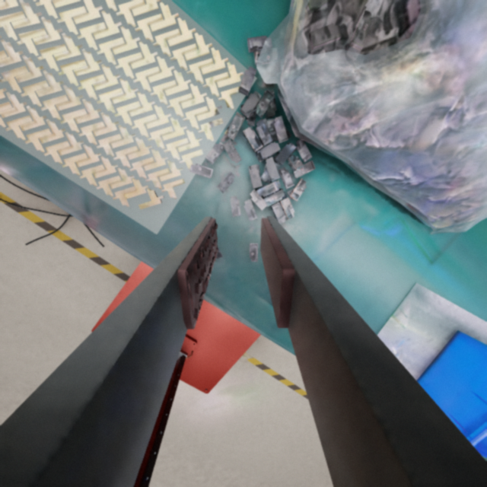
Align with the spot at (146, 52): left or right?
left

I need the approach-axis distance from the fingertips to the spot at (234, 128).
about 106 mm

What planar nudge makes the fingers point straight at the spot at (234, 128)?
6 mm left, 69 mm up

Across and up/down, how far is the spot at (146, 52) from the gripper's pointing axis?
81 mm left, 127 mm up

